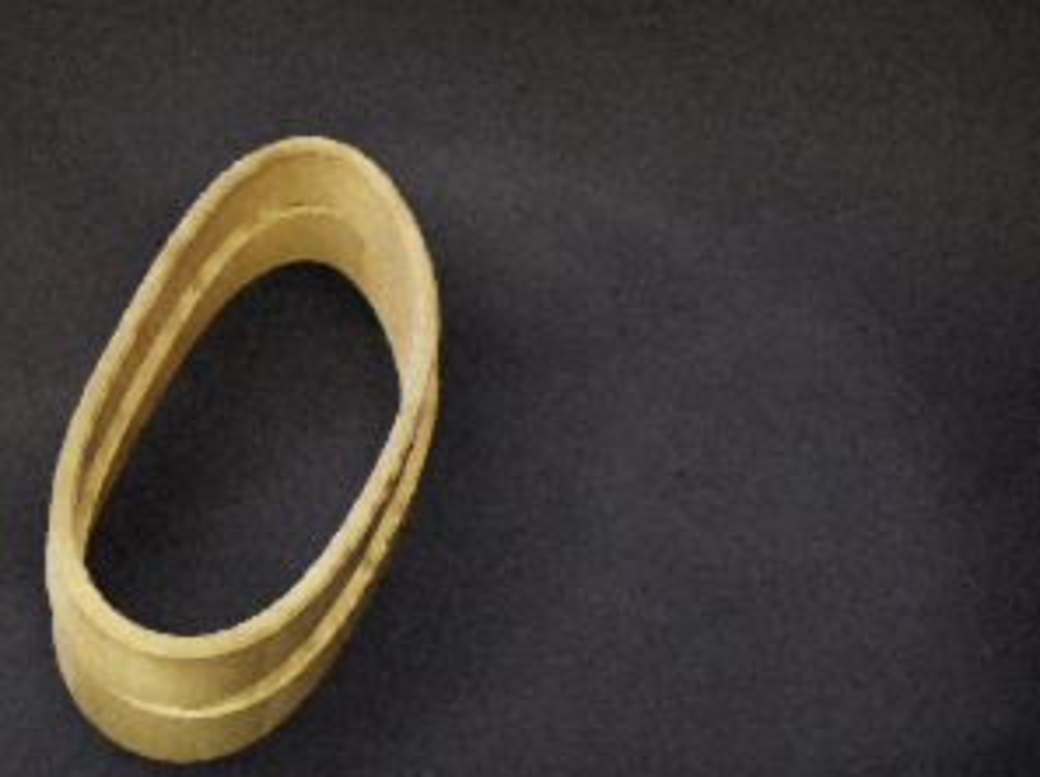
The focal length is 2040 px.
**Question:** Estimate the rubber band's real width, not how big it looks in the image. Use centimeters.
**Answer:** 2.5

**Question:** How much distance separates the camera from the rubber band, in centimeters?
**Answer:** 13.1

